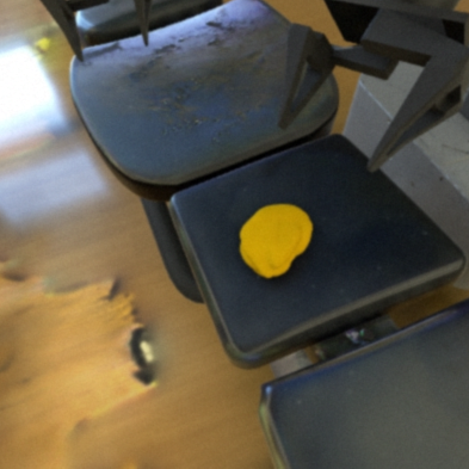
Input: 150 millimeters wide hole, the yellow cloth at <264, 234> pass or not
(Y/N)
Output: Y.
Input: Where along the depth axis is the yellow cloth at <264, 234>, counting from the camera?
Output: 320 millimeters.
